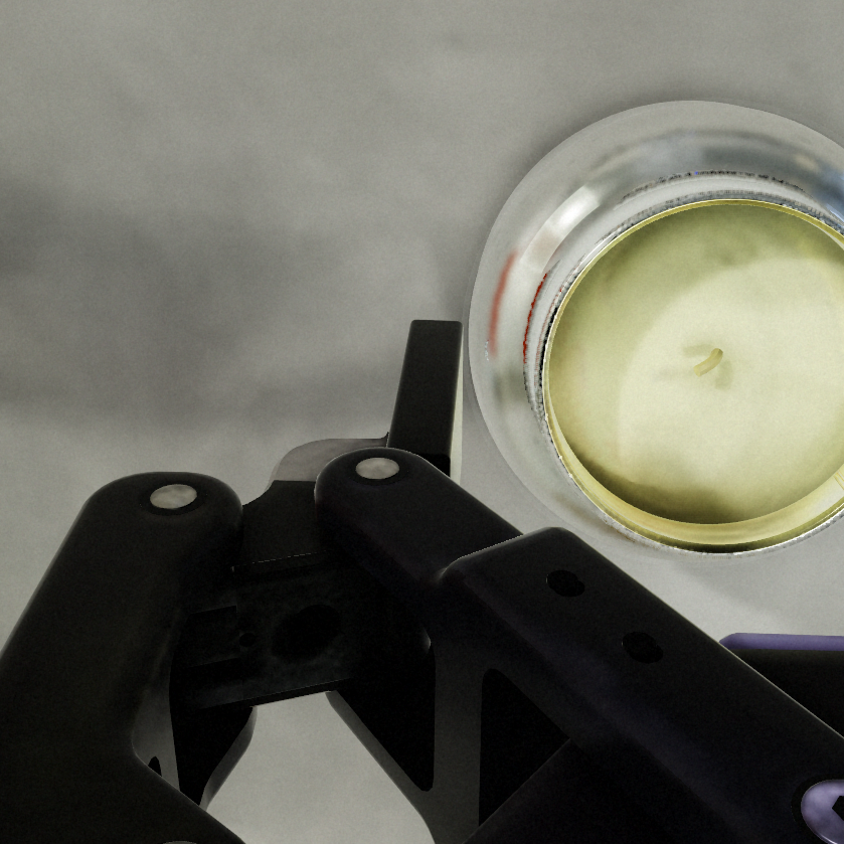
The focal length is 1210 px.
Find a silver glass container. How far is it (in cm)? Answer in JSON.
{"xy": [719, 261], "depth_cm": 19.5}
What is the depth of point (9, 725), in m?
0.082
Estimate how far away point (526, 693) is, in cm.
8.8
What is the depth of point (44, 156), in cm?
24.0
